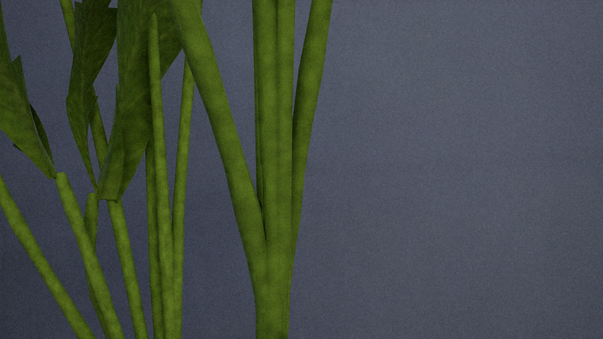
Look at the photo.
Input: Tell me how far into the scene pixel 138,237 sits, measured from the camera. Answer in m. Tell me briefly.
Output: Pixel 138,237 sits about 0.364 metres away.
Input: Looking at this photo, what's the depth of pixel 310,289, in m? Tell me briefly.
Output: 0.357 metres from the camera.
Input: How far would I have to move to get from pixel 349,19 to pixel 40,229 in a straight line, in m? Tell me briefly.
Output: Roughly 0.190 metres in a straight line.
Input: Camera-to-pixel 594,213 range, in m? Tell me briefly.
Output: It's about 0.332 metres away.
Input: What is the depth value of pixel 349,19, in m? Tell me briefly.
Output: Looks like 0.330 metres.
